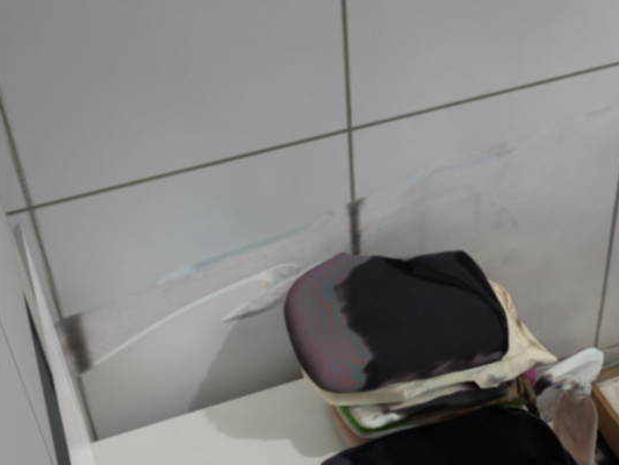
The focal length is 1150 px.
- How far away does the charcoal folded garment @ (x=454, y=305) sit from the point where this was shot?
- Looks like 1.21 m.
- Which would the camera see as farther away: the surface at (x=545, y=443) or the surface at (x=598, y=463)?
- It would be the surface at (x=598, y=463).
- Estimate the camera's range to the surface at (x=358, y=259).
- Roughly 1.26 m from the viewpoint.
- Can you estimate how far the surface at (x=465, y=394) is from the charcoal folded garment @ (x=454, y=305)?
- Around 0.10 m, point to point.
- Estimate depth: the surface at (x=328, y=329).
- It's roughly 1.20 m from the lens.
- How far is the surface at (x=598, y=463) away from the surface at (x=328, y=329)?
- The distance is about 0.55 m.
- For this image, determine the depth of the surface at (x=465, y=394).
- 1.23 m or so.
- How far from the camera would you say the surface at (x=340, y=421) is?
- 1.30 m from the camera.
